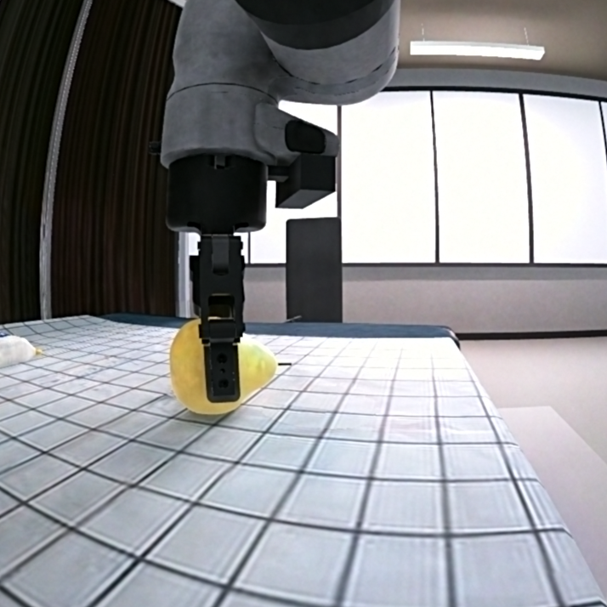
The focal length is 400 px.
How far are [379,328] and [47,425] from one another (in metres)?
0.559

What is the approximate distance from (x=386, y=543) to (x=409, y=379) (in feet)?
0.819

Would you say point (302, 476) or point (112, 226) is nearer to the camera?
point (302, 476)

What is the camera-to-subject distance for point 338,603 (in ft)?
0.359

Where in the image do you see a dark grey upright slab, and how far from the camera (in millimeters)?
(313, 289), 1479 millimeters

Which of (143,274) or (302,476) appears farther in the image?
(143,274)

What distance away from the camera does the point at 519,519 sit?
0.463 ft

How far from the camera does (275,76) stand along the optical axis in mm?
252

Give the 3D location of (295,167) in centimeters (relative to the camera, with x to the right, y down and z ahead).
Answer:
(-0.7, -9.4, 26.9)

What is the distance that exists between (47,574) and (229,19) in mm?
328

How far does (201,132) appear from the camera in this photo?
239 mm

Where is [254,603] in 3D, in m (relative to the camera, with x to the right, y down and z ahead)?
(-0.019, 0.101, 0.110)

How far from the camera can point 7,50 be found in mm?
547

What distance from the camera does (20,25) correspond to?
56.1cm

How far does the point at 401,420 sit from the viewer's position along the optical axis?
276mm

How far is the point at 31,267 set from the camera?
0.826 m

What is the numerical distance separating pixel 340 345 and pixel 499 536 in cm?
43.0

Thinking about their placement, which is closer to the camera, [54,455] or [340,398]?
[54,455]
